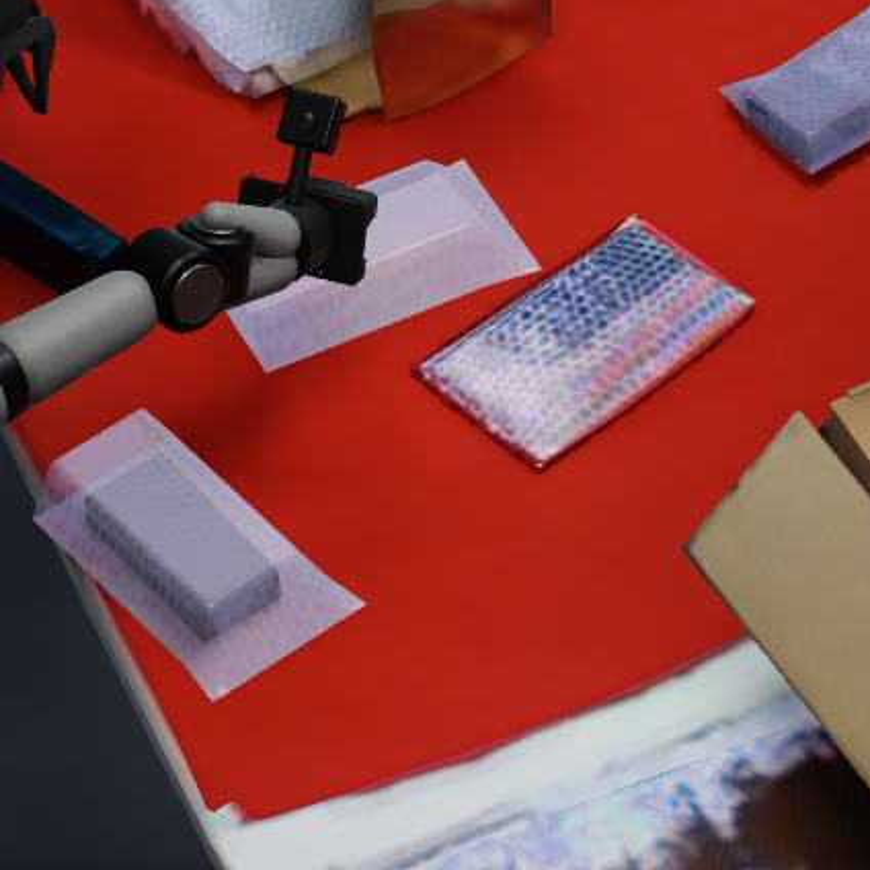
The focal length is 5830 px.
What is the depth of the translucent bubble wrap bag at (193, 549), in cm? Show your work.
True size: about 11.8 cm
Endpoints: (129, 613), (244, 500)
Size in pixels = sqrt((244 - 129)^2 + (613 - 500)^2) = 161 px
Depth = focal length * true size / size in pixels = 5830 * 11.8 / 161 = 427.3 cm
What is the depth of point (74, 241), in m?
4.498
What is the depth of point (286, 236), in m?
4.274
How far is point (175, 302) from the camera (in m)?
4.172
